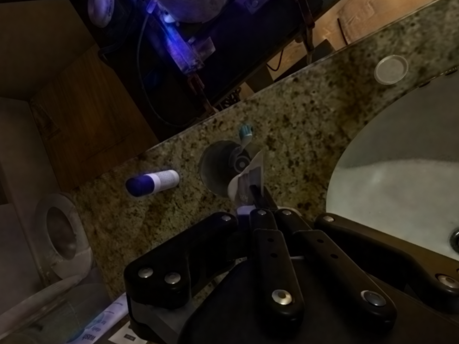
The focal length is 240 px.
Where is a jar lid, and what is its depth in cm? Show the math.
Position in the image: (389, 67)
Edges: (384, 57), (396, 81)
Size in the image = √((396 - 384)² + (81 - 57)²) = 27 px
Physical size ≈ 3.6 cm
Distance from the camera = focal length × physical size / size in the image = 240 × 3.6 / 27 = 32.0 cm
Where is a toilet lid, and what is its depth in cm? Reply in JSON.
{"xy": [48, 298], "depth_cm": 111.3}
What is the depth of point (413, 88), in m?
0.332
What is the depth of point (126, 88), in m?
0.641
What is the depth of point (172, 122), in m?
0.600
